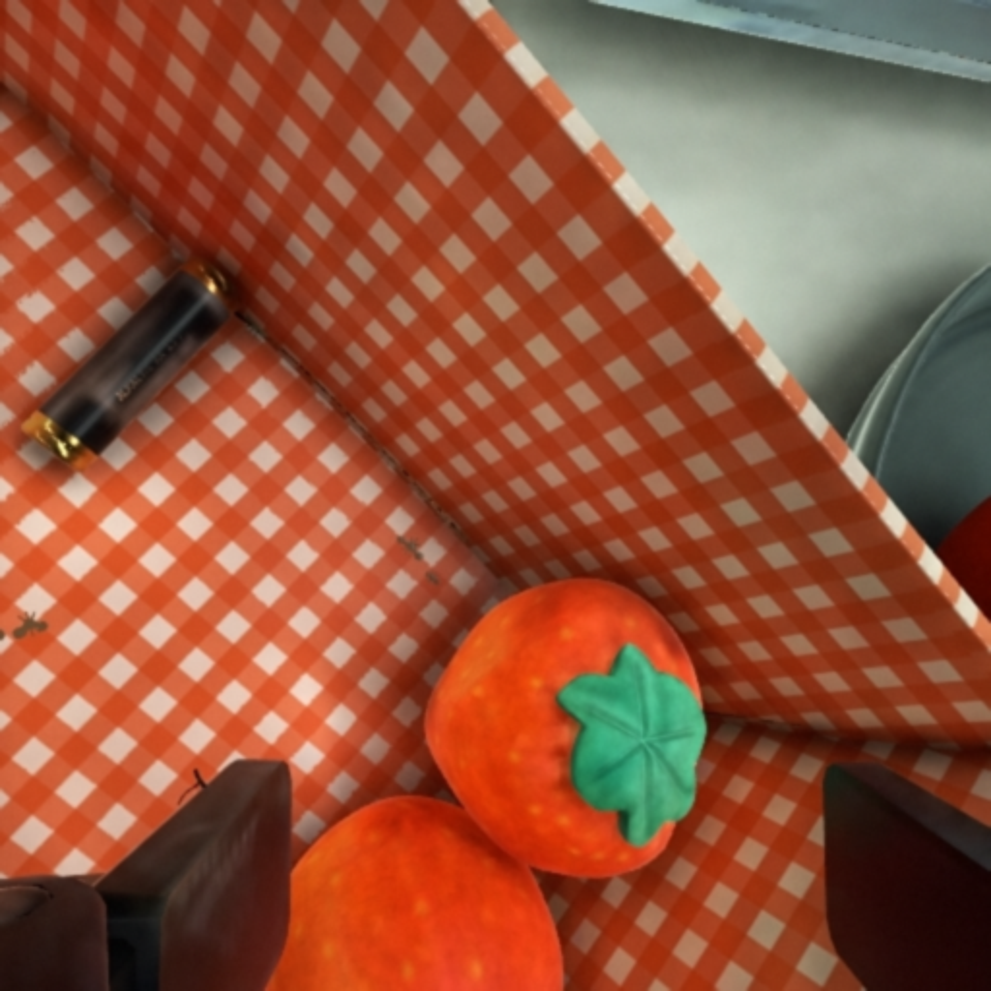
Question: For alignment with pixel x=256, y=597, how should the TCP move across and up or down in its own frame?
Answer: Left: 60mm, up: 23mm

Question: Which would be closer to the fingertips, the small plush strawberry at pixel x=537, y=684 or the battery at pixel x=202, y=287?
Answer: The small plush strawberry

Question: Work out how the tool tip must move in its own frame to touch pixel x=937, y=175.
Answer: Right: 146mm, up: 161mm, forward: 167mm

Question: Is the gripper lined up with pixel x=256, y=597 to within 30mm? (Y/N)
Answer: N

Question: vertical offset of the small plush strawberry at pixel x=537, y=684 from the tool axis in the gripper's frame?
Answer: Up: 10mm

